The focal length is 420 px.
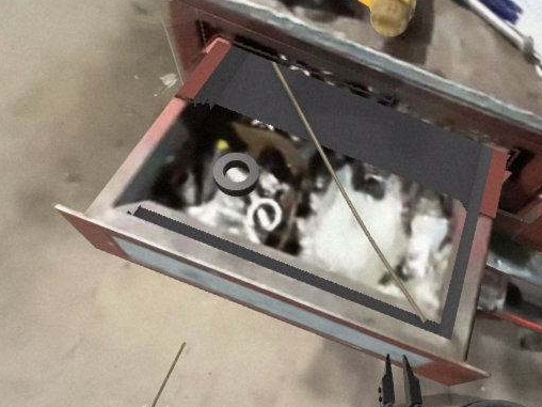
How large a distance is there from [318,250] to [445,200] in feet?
0.667

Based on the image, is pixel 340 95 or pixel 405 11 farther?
pixel 340 95

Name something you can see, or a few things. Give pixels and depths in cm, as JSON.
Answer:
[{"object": "open drawer", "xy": [300, 228], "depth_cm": 55.3}]

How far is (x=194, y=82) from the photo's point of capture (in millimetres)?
593

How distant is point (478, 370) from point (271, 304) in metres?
0.248

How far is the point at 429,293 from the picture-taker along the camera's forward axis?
0.507 meters

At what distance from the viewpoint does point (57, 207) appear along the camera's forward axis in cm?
51.0

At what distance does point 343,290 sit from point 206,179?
23.4 centimetres

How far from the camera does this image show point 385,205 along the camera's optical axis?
56.7cm

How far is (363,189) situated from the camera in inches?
22.79

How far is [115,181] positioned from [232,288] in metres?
0.180

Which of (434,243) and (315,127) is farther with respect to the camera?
(315,127)

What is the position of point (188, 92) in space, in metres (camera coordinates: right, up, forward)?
(-0.103, 0.145, 0.585)

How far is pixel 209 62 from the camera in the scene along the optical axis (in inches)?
24.04

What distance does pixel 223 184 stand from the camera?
562mm

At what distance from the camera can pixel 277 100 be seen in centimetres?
65.2

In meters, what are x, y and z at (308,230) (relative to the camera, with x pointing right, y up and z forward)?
(0.051, -0.035, 0.551)
